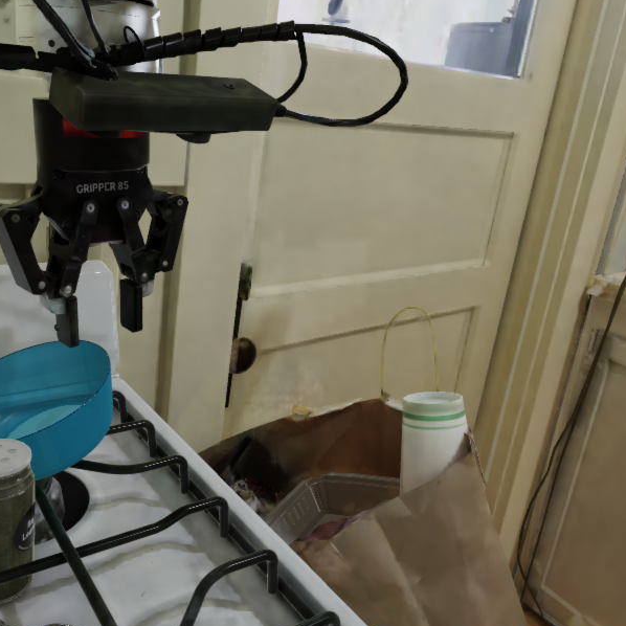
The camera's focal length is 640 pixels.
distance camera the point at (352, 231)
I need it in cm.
around 111.3 centimetres
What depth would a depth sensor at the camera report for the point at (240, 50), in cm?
around 69.5 centimetres
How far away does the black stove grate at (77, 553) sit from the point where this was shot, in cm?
around 37.5 centimetres
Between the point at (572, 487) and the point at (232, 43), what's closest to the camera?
the point at (232, 43)
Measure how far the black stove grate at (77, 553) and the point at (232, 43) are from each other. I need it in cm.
around 32.4 centimetres
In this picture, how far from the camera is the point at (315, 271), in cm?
around 108.7 centimetres
